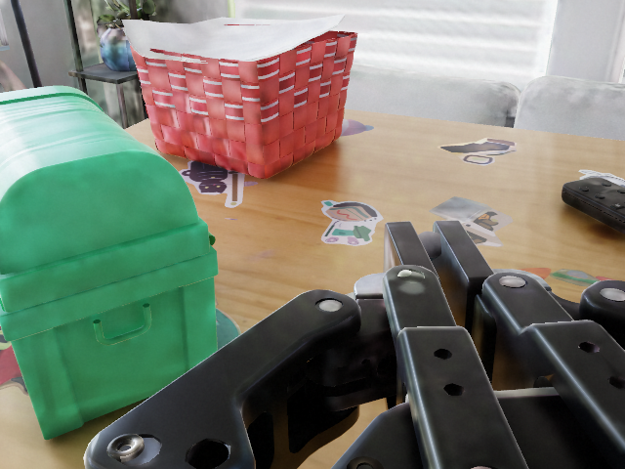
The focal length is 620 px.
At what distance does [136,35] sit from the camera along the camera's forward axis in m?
0.440

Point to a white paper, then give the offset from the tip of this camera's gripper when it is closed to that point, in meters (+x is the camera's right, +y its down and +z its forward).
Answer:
(251, 46), offset (-0.076, -0.146, 0.289)

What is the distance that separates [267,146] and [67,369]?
245 mm

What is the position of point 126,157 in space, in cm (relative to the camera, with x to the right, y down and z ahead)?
(-6.4, -2.7, 21.3)

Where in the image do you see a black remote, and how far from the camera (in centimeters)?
(604,207), 37.5 centimeters

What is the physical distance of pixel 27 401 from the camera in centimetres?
25.0

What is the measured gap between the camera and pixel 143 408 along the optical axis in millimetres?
92

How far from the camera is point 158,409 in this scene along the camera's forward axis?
0.302 feet

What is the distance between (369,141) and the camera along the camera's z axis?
52.4 cm

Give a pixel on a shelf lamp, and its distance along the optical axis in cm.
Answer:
[105,72], 195.3 cm

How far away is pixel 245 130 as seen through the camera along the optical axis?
1.425ft

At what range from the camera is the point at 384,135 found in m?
0.537

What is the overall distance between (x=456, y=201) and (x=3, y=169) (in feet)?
0.942

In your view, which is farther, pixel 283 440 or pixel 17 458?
pixel 17 458

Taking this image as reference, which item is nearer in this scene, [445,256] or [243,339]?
[243,339]

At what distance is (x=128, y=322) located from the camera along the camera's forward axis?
229 mm

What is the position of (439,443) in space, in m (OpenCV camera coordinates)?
(0.016, 0.027, 0.078)

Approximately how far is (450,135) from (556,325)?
45.1cm

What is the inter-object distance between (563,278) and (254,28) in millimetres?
329

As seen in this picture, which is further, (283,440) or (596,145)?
(596,145)

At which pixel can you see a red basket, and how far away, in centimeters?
(213, 125), 44.9 centimeters
